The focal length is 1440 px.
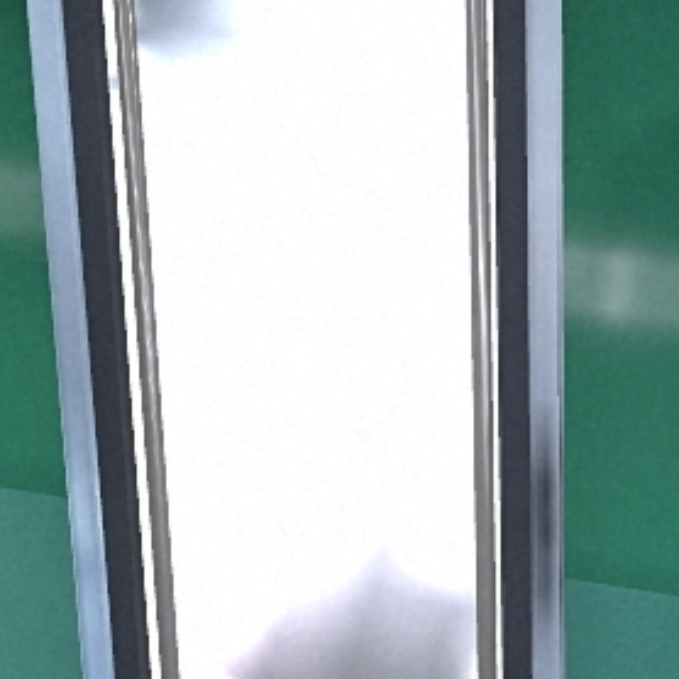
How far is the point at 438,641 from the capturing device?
90 millimetres

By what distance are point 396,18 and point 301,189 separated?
0.44 inches

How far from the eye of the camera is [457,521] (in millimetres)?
88

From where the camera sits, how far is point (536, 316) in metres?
0.081

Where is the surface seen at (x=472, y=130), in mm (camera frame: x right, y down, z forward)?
(7, -12, 80)

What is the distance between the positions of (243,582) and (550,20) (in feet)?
0.127

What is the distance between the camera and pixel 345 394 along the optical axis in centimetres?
8.6

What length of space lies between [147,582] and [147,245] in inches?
0.86

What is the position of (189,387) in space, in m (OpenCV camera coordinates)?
(-0.009, 0.003, 0.087)

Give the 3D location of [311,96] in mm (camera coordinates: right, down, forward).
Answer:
(-2, -14, 82)

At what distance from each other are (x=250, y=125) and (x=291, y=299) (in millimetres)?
11

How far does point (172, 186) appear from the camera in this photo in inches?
3.29

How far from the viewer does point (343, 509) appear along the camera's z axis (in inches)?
3.47

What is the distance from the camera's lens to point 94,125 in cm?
7.9

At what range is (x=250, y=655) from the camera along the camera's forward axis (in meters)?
0.091

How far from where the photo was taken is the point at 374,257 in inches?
3.31
